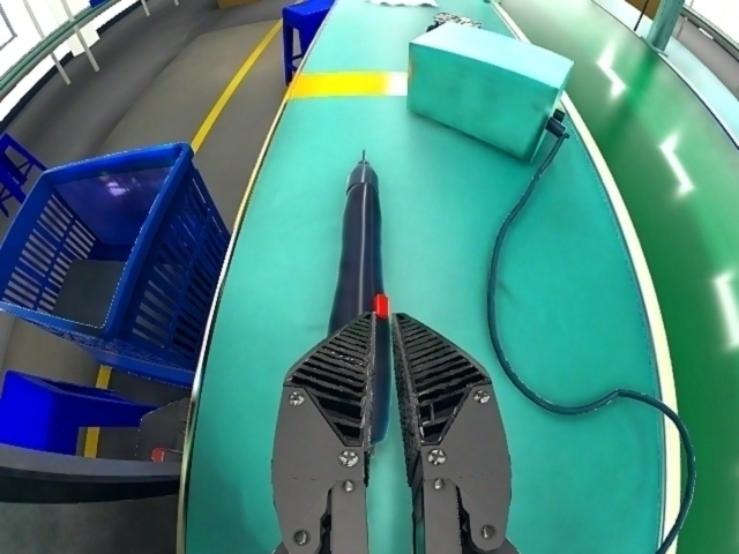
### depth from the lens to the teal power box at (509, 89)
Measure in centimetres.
Around 25.5 cm.

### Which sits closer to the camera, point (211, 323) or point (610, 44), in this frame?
Point (211, 323) is closer to the camera.

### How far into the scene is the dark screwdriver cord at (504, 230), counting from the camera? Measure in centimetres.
Roughly 25.2 cm.

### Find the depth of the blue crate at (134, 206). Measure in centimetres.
73.4 cm or so.

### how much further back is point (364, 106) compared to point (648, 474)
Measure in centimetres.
My estimate is 19.5 cm.

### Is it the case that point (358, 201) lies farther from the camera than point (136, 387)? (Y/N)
N

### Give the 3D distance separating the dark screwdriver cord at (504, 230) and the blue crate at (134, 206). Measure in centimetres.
Estimated: 88.7 cm.

